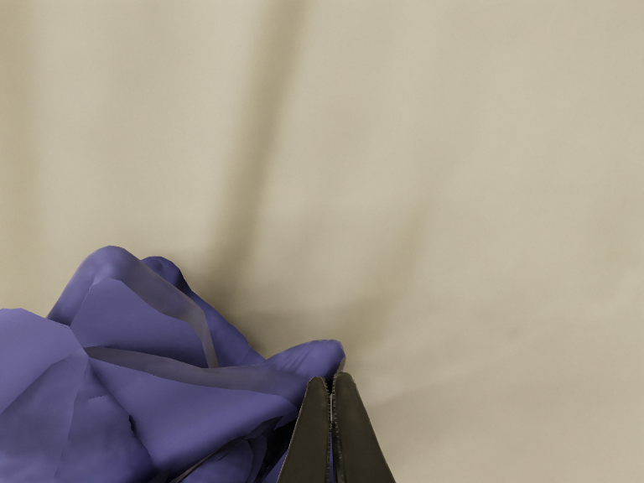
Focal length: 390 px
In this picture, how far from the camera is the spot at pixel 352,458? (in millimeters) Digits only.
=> 68
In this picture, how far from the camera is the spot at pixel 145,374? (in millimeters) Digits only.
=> 86
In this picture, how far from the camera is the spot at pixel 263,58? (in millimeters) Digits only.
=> 144
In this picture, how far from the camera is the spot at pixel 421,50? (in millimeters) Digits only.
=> 150
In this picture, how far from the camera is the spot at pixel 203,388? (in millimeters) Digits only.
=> 87
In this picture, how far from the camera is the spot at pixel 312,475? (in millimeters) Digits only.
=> 65
